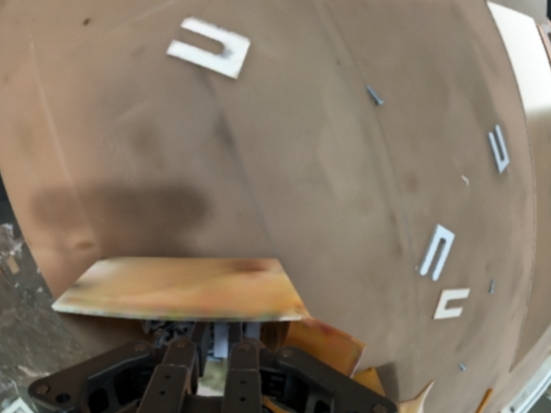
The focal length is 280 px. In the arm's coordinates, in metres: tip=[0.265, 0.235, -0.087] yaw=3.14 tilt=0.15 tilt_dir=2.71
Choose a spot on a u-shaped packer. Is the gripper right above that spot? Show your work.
U-shaped packer: at (440, 262)
Where the gripper would land: (219, 323)
Gap right in the image ≈ 0.214 m
Gap up in the image ≈ 0.021 m
Image right, in the arm's axes = (cos(yaw), sin(yaw)) = (cos(3.14), sin(3.14)) = (-1.000, 0.002)
Image up, in the arm's axes = (-sin(yaw), cos(yaw)) = (-0.002, -1.000)
Move = gap right × image right + gap up × image up = 0.214 × (-1.000, 0.002) + 0.021 × (-0.002, -1.000) = (-0.214, -0.021) m
New position = tip + move = (0.265, 0.235) + (-0.214, -0.021) = (0.051, 0.214) m
Length of the move = √((-0.214)² + (-0.021)²) = 0.215 m
Lined up (within 0.02 m)? 0.215 ≥ 0.02, so no
